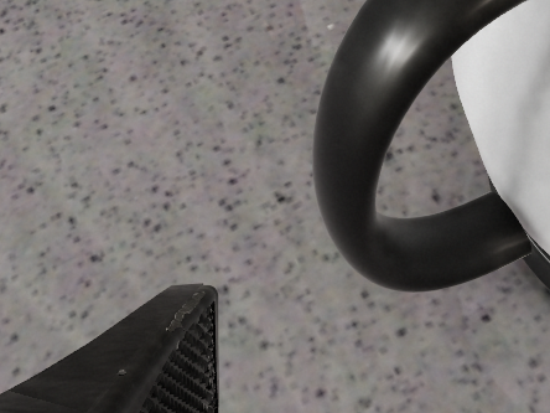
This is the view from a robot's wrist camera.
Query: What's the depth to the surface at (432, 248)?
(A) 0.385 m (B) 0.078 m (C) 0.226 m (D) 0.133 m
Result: (C) 0.226 m
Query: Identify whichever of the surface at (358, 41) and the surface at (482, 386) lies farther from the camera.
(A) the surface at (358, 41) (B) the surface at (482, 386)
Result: (B) the surface at (482, 386)
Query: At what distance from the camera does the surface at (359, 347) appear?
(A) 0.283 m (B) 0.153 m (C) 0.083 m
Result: (A) 0.283 m
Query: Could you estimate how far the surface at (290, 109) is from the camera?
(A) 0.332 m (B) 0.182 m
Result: (A) 0.332 m
